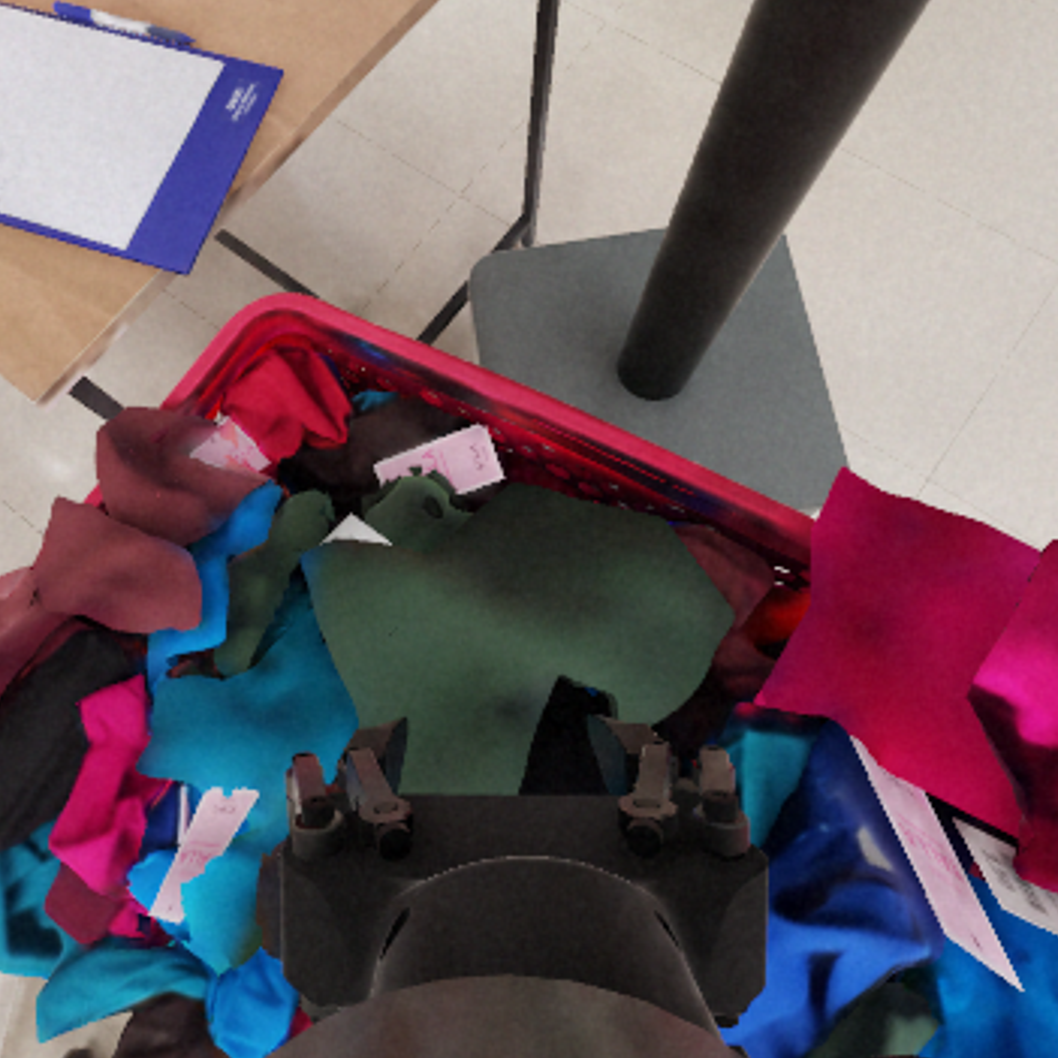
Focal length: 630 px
How broad is the maroon garment at 94,574?
=> 2.6 inches
